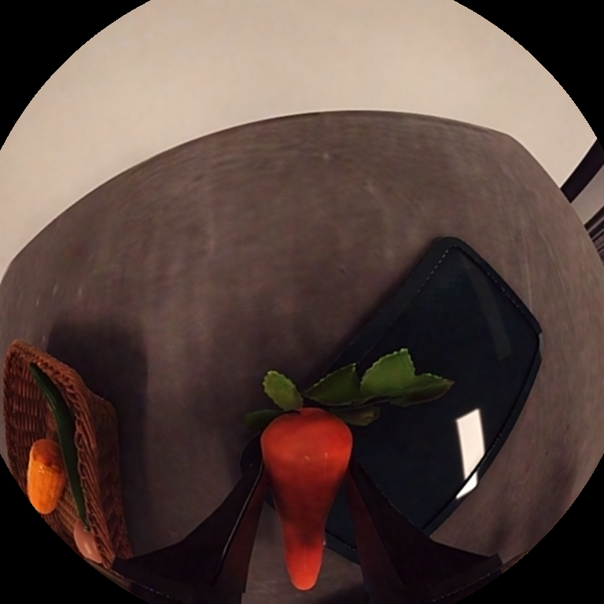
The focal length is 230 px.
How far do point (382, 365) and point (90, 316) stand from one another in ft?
0.901

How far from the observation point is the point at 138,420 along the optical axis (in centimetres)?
14.2

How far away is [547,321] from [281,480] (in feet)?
0.966

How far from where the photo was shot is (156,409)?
146 mm

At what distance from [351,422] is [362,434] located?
37mm

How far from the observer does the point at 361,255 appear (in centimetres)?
18.4

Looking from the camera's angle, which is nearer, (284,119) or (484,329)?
(484,329)

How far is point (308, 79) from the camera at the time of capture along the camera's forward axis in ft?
0.736

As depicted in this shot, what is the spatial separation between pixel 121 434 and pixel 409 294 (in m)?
0.268

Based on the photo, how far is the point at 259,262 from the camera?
185 mm

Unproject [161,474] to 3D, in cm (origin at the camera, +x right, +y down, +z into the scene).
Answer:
(-11.3, 13.9, 12.6)

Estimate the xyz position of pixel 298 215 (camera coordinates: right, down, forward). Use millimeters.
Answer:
(-3, -79, 201)

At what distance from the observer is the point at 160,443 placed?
13.6 centimetres

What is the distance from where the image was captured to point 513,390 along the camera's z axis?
131 mm

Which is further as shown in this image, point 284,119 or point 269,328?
point 284,119

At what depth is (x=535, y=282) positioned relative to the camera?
0.553 feet

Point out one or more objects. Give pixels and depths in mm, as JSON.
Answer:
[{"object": "red carrot", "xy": [295, 485], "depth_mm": 74}]

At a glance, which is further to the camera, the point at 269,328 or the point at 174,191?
the point at 174,191
